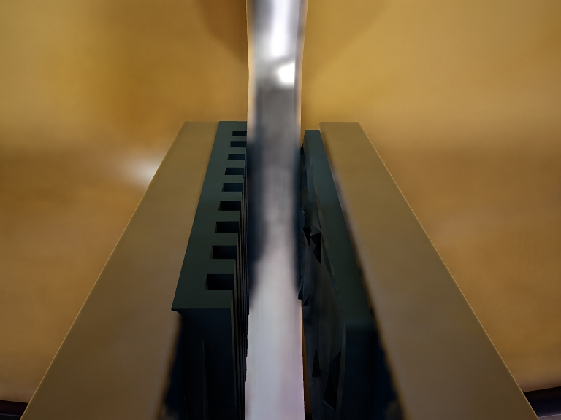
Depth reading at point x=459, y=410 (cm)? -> 2.7
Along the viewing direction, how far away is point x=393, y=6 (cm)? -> 9.3
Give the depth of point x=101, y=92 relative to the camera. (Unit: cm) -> 9.7
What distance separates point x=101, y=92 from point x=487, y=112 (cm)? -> 7.4
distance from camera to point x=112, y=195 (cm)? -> 10.2
